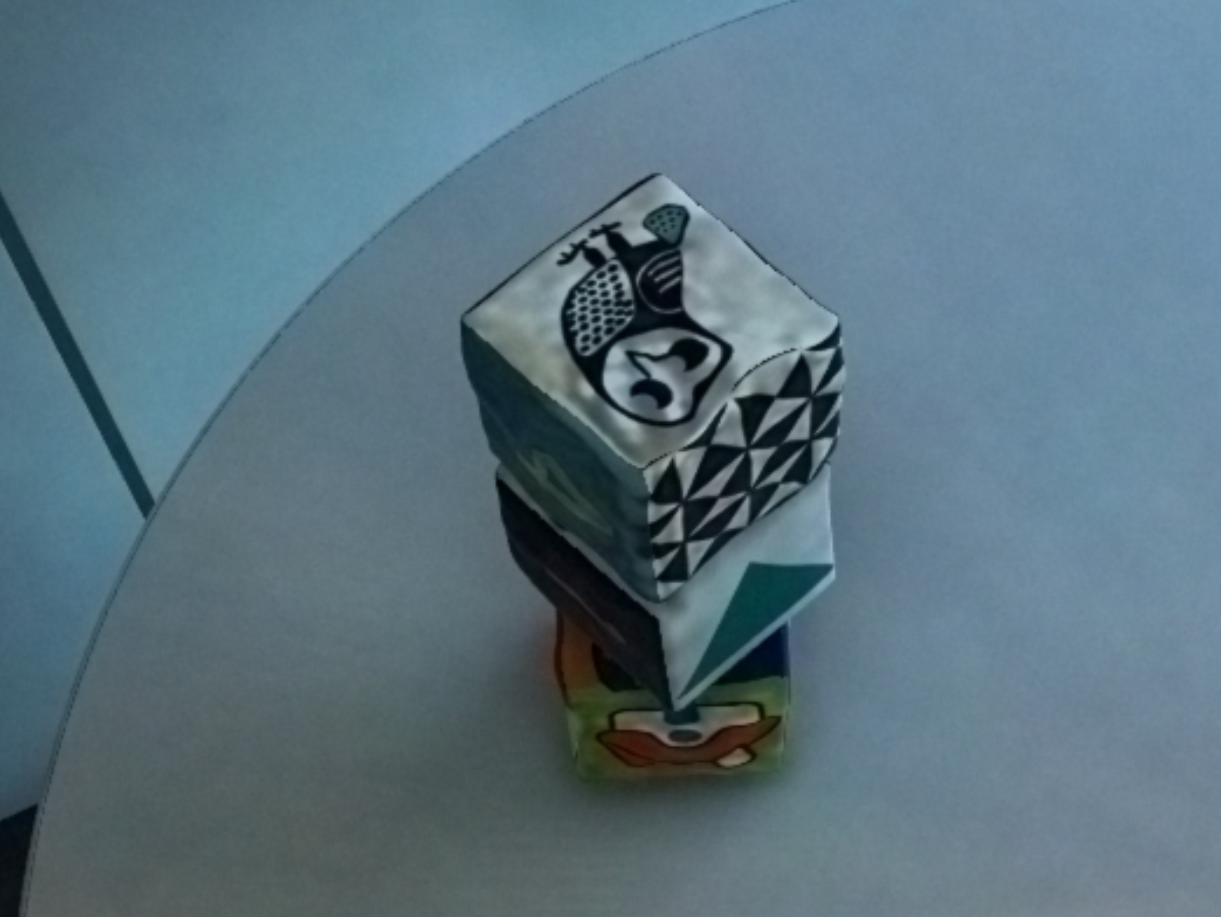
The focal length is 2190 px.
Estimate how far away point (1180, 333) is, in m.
0.914
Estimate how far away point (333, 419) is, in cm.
87.1
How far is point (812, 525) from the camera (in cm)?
70.7
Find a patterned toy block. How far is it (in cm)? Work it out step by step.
Location: (656, 412)
Edges: (552, 244), (769, 513)
Apparent size = √((769 − 552)² + (513 − 244)²) = 346 px
Physical size ≈ 10.3 cm
Distance = focal length × physical size / apparent size = 2190 × 10.3 / 346 = 65.2 cm
